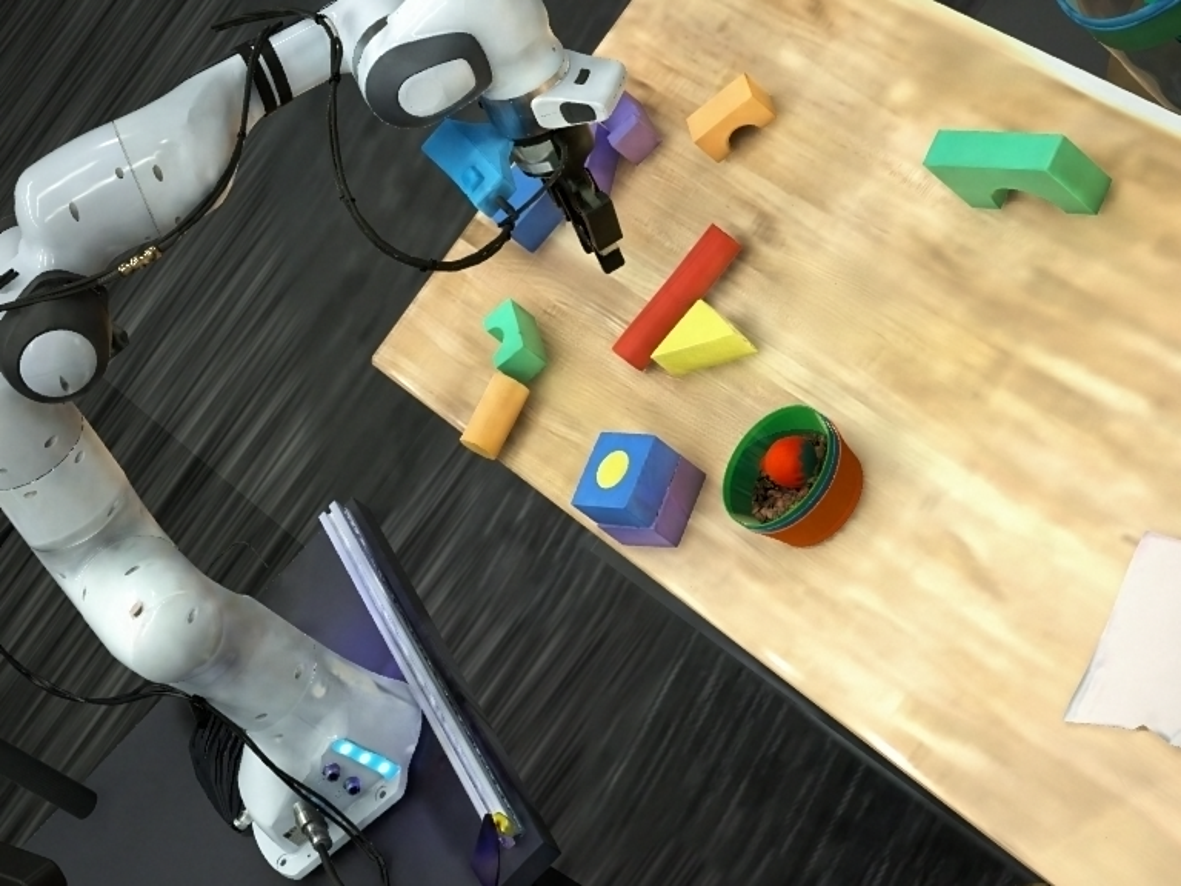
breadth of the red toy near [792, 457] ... 0.04 metres
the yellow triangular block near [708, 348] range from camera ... 3.50 metres
